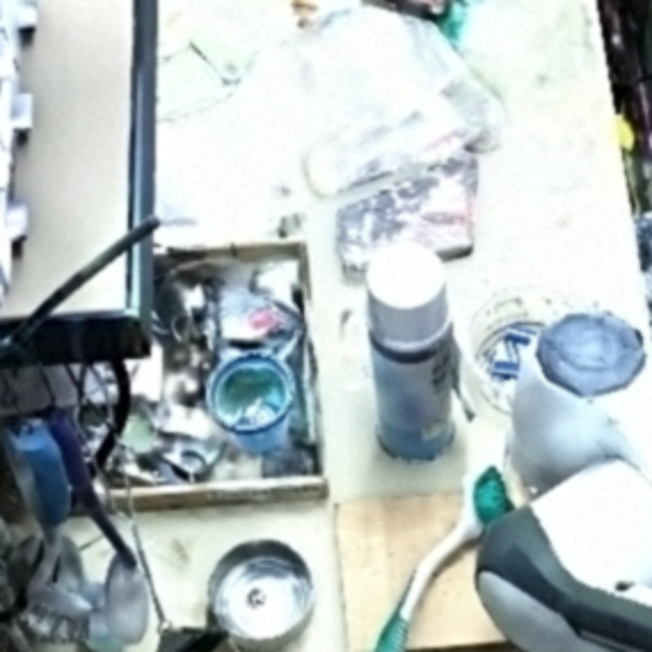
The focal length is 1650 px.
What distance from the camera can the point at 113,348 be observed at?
89.4 centimetres

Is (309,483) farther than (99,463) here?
Yes

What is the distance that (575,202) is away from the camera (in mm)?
1571

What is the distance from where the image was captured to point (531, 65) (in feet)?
5.443

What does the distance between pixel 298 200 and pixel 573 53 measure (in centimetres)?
32.3

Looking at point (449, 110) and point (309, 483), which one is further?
point (449, 110)

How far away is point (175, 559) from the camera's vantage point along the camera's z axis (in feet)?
4.625

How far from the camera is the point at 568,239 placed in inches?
61.07

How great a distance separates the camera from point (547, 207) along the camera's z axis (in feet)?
5.155

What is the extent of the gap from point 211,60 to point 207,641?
646 mm

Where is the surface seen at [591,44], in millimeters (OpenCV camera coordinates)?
(269, -285, 1667)

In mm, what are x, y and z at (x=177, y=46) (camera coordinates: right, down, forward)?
(-153, -288, 1697)

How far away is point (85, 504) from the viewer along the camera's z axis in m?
1.018

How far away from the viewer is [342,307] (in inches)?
60.26

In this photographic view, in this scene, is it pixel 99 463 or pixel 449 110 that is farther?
pixel 449 110

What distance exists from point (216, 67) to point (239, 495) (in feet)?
1.586

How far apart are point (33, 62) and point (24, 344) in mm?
177
